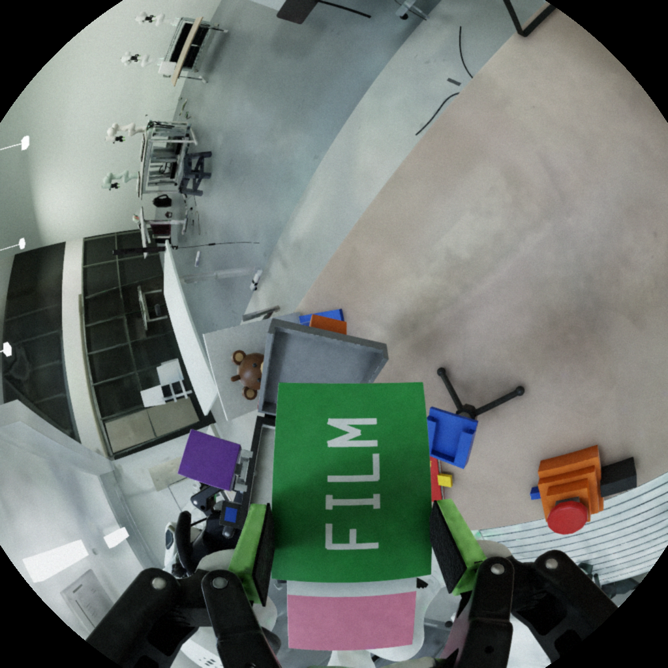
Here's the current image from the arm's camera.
whether the film pack @ (x=331, y=432) is farther from the viewer than the tripod @ (x=441, y=432)
True or false? Answer: False
How far into the scene is the bear @ (x=247, y=372), counting from the camera? I need it in cm. Number only. Answer: 43.8
Range to the purple block @ (x=220, y=460)? I need it in cm. Number only. Answer: 21.3
What's the depth of the orange stepped block @ (x=567, y=507) in this frame? I need it in cm. Number only. Answer: 19.0
Is point (x=354, y=103) further back in the scene than point (x=340, y=289)? True or false? Answer: True
Relative to the camera, is point (x=374, y=488) farther off than point (x=355, y=233)? True or false? Answer: False
Can you estimate how far the purple block @ (x=220, y=460) is from the tripod @ (x=441, y=432)? I need it in cm. Number only. Answer: 23.8
Estimate the distance between the camera and point (x=294, y=440). I need it in cm. Number only. Answer: 11.2
